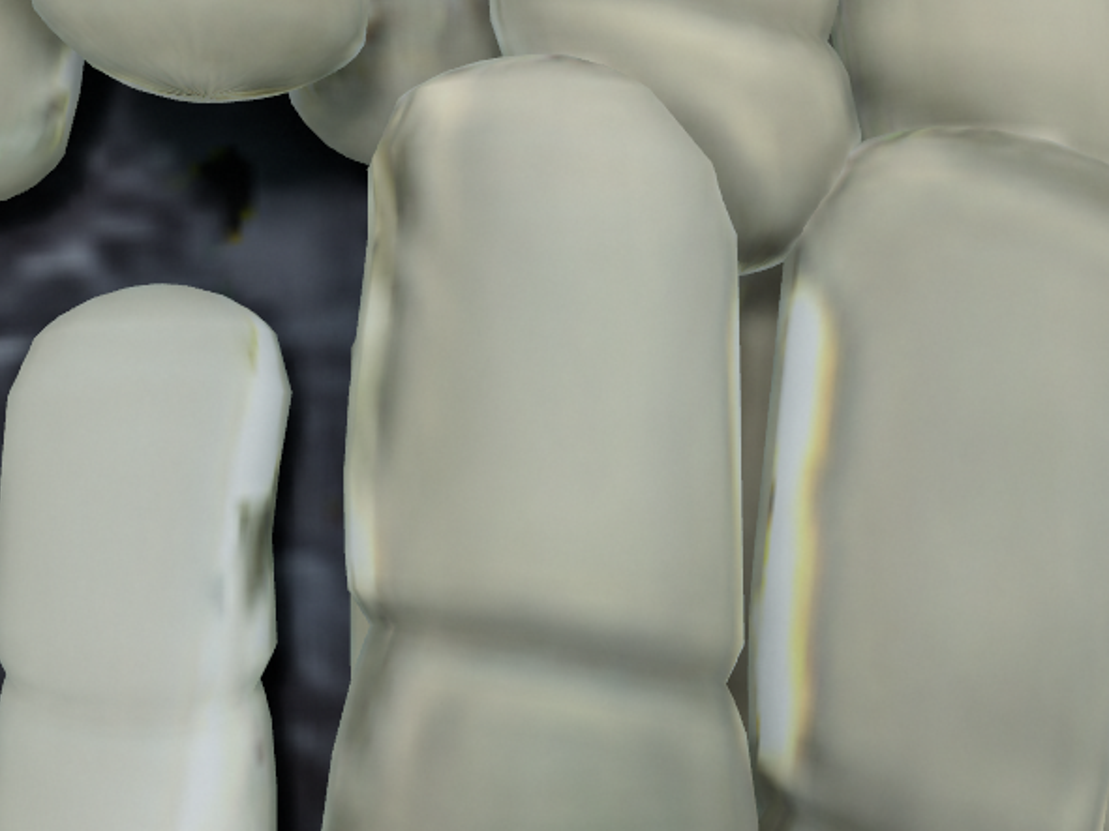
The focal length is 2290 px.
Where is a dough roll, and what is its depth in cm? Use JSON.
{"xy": [483, 711], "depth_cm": 12.2}
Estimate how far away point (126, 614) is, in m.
0.142
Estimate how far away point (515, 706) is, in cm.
12.1
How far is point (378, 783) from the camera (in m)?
0.124
